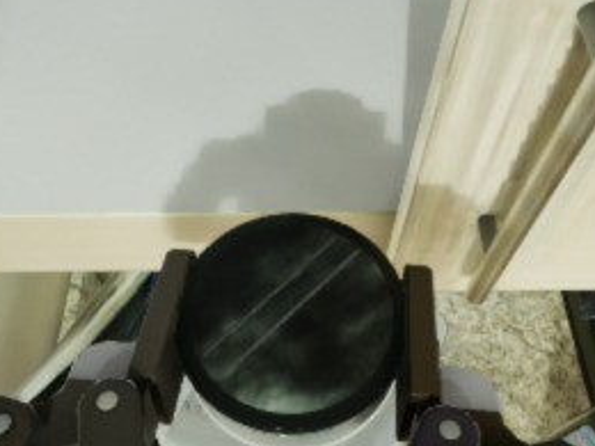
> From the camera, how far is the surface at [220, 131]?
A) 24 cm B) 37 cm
B
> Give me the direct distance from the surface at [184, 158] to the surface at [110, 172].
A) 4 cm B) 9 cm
A
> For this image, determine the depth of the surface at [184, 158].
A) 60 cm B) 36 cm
B
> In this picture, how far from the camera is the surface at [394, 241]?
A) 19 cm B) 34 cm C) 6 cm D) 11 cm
B
